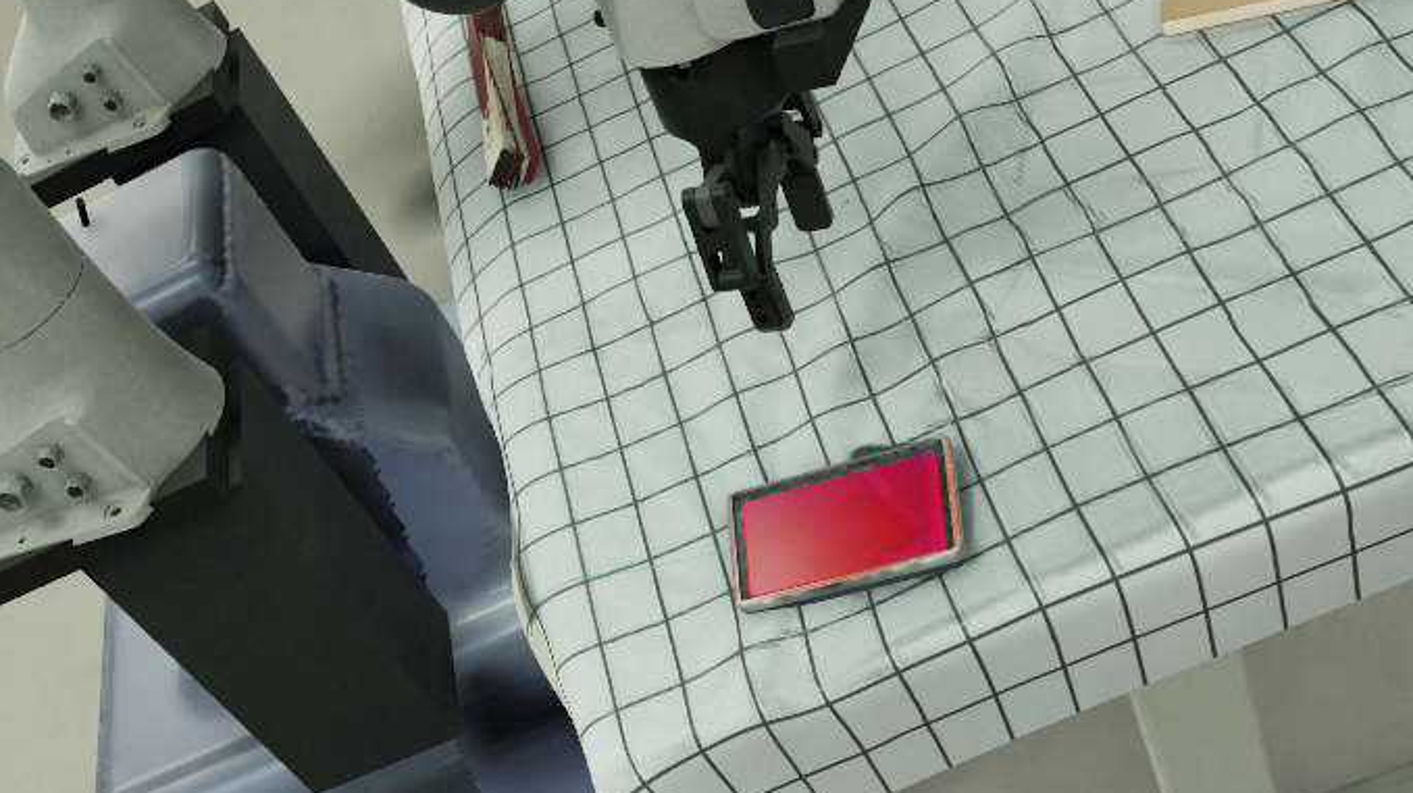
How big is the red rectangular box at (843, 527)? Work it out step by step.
Real size: about 12.6 cm
Endpoints: (730, 556), (959, 499)
Size in pixels = sqrt((959 - 730)^2 + (556 - 499)^2) = 236 px
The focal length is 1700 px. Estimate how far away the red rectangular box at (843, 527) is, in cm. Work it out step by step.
Distance from the camera = focal length * real size / size in pixels = 1700 * 12.6 / 236 = 90.8 cm
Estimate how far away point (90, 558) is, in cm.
118.2
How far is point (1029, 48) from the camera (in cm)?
109.1
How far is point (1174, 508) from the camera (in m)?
0.839
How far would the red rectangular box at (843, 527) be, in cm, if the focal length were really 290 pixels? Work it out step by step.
Distance from the camera = focal length * real size / size in pixels = 290 * 12.6 / 236 = 15.5 cm
